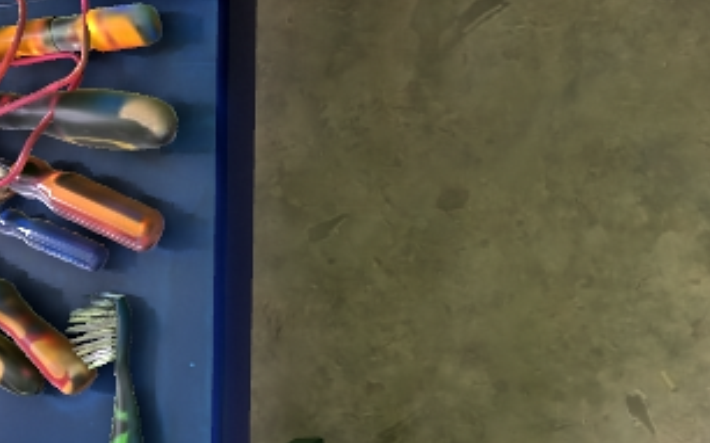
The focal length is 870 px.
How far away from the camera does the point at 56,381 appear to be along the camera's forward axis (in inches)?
18.84

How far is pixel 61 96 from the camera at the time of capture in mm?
480

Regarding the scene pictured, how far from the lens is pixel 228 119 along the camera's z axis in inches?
19.37

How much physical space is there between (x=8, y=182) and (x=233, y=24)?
0.467 feet

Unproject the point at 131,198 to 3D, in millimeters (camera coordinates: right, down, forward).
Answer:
(-116, -11, 485)

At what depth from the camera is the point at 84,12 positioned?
1.592 feet

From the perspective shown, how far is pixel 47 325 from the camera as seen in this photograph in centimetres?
49.0

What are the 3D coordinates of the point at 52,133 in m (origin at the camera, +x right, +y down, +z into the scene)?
(-0.155, -0.044, 0.485)

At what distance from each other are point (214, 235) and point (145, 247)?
0.036 meters

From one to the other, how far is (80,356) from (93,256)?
54mm

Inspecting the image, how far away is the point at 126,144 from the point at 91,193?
32 mm

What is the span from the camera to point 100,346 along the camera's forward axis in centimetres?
48.4

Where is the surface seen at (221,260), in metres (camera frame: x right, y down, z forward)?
(-0.071, 0.022, 0.486)

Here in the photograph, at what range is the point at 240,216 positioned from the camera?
505mm

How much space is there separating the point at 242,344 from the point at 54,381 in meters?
0.098

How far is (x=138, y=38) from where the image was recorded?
1.578ft

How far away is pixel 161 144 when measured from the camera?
47.3cm
